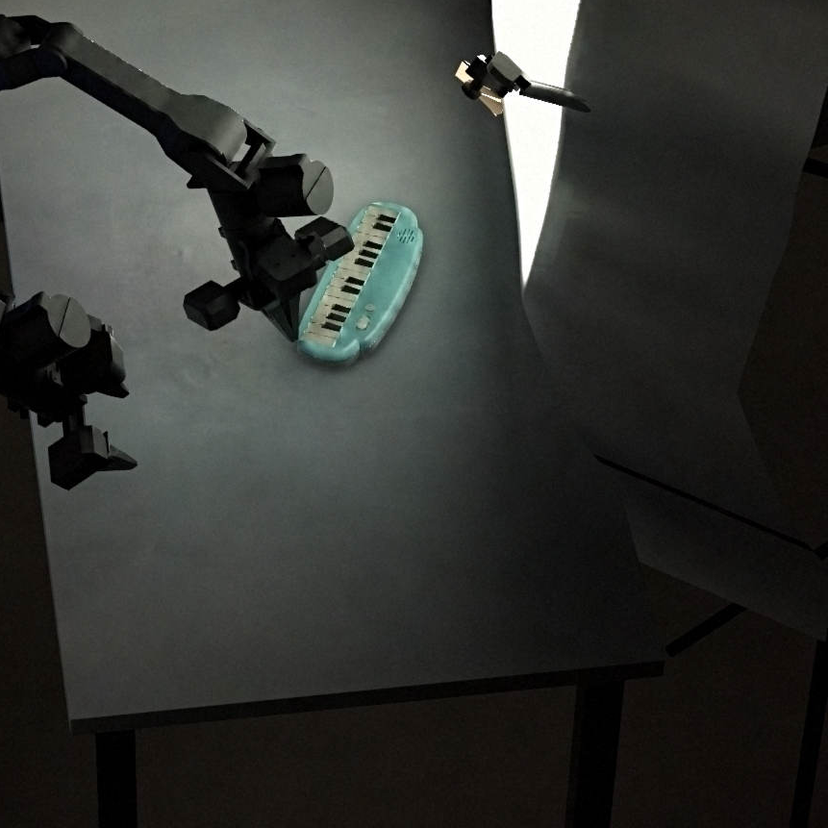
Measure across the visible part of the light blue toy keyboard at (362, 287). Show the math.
Real span ≈ 9.6 cm
Edge pixels: (326, 269), (401, 306)
Span in pixels = √((401 − 326)² + (306 − 269)²) = 84 px
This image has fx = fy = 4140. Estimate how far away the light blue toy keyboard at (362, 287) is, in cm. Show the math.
Depth = focal length × real span ÷ span in pixels = 4140 × 9.6 ÷ 84 = 473.1 cm
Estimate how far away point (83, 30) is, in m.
4.80
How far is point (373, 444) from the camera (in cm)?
432.4
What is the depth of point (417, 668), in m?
4.10
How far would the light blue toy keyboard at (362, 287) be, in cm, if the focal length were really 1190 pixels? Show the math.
Depth = focal length × real span ÷ span in pixels = 1190 × 9.6 ÷ 84 = 136.0 cm
